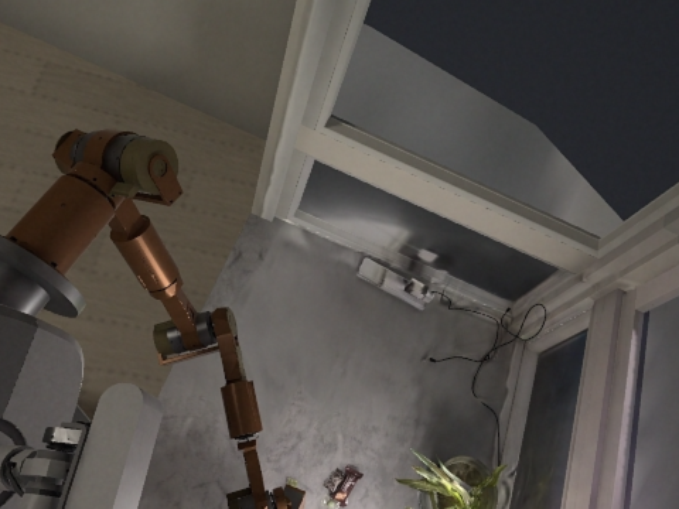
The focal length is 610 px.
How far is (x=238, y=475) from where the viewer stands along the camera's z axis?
1.398m

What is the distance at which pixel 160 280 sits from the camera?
3.412 feet

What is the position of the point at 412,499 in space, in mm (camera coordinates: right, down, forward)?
(175, 588, 1457)

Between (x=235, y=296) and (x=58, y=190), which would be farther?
(x=235, y=296)

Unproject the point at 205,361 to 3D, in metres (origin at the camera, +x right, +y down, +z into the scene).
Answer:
(-0.318, 0.255, 1.487)

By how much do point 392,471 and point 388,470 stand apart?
11mm

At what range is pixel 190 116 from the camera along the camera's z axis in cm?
232.3

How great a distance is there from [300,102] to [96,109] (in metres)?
1.308

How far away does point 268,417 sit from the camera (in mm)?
1464

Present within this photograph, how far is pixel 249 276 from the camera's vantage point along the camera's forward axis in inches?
63.00

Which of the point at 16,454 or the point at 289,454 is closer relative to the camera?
the point at 16,454

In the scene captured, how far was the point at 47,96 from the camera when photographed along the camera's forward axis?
7.292ft

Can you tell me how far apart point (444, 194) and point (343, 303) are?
449mm

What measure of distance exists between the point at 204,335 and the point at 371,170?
0.511 meters

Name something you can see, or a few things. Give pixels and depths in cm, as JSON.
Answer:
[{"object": "brown chocolate bar", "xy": [350, 480], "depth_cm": 142.7}, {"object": "potted spider plant", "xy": [436, 488], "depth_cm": 132.4}, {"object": "white electrical adapter", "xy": [422, 294], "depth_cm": 161.8}]

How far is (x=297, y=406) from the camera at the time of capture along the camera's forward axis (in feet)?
4.889

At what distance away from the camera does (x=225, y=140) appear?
7.595 feet

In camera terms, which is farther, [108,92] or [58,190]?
[108,92]
